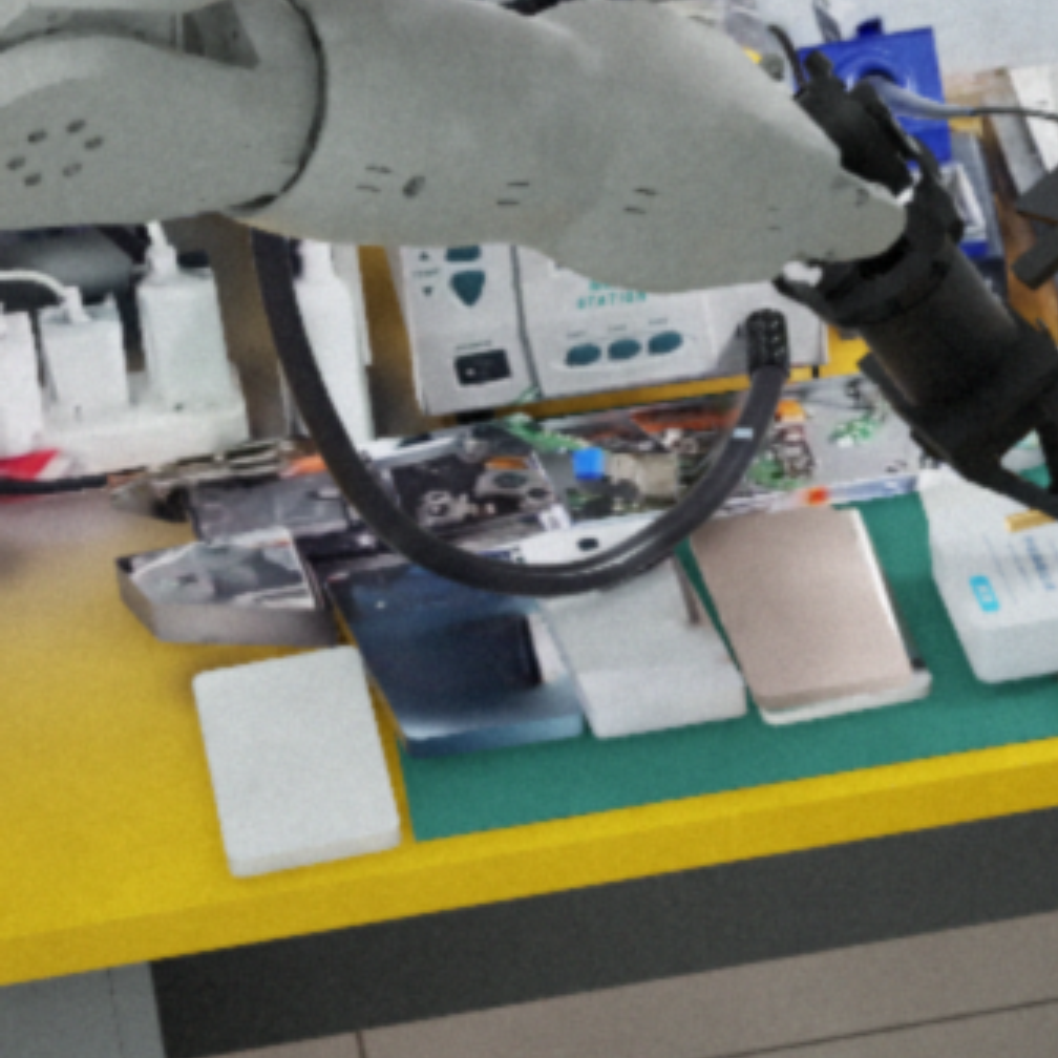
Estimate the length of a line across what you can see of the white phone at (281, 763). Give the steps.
Actual size ≈ 7.5 cm
Edge pixels: (211, 777), (380, 744)
Size in pixels = √((380 - 211)² + (777 - 744)²) = 172 px
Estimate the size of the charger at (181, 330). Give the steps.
Actual size ≈ 8.1 cm
Edge pixels: (167, 245), (194, 408)
Size in pixels = √((194 - 167)² + (408 - 245)²) = 165 px
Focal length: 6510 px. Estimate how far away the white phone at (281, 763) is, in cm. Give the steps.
Distance = focal length · actual size / size in pixels = 6510 · 7.5 / 172 = 283.9 cm
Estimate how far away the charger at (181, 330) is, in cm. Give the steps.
Distance = focal length · actual size / size in pixels = 6510 · 8.1 / 165 = 319.6 cm
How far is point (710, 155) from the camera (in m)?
2.62
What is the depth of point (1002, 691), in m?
2.85
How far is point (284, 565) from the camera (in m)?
2.95
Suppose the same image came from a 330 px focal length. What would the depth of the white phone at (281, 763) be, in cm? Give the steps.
Distance = focal length · actual size / size in pixels = 330 · 7.5 / 172 = 14.4 cm
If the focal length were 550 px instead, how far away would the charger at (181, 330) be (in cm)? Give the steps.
Distance = focal length · actual size / size in pixels = 550 · 8.1 / 165 = 27.0 cm
